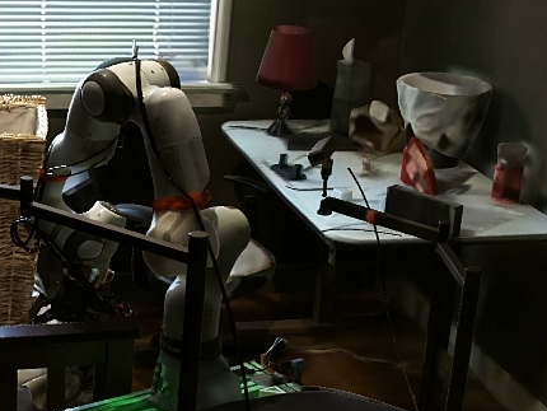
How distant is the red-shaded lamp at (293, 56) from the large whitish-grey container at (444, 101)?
0.55m
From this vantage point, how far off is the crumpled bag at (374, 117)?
5.06m
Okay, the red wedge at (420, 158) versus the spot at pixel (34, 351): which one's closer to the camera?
The spot at pixel (34, 351)
